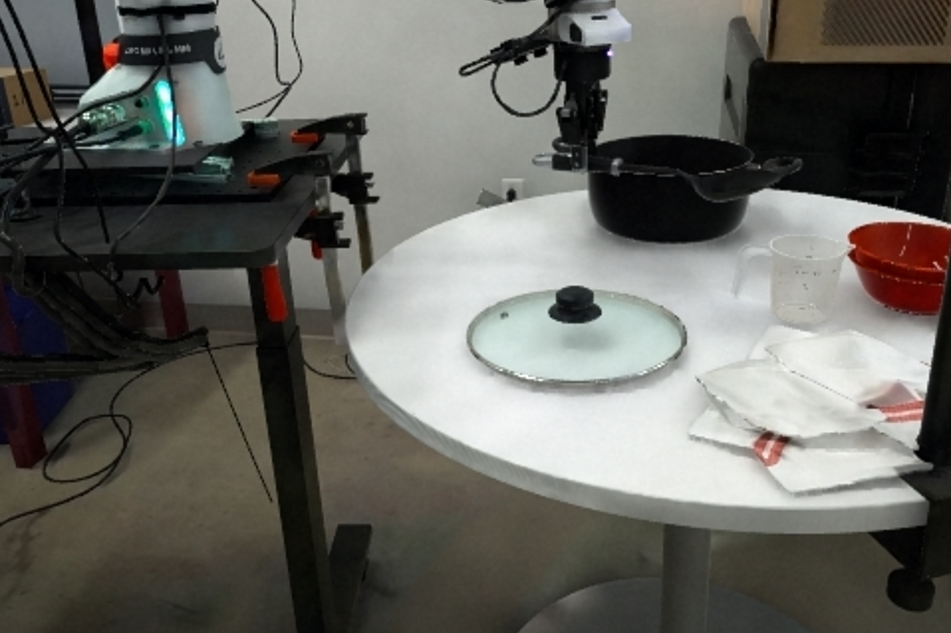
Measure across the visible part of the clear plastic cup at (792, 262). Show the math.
Physical size ≈ 10.2 cm
Edge pixels: (774, 313), (802, 234)
Apparent size = √((802 - 774)² + (313 - 234)²) = 84 px
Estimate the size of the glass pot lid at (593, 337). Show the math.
Physical size ≈ 24.3 cm
Edge pixels: (467, 337), (686, 337)
Apparent size = 686 - 467 = 219 px
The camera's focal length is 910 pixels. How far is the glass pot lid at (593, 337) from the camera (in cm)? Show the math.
Depth = focal length · physical size / apparent size = 910 · 24.3 / 219 = 101.0 cm
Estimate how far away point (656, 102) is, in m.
2.289
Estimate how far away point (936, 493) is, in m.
0.733
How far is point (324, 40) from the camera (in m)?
2.415
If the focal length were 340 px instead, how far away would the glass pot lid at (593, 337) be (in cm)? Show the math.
Depth = focal length · physical size / apparent size = 340 · 24.3 / 219 = 37.7 cm
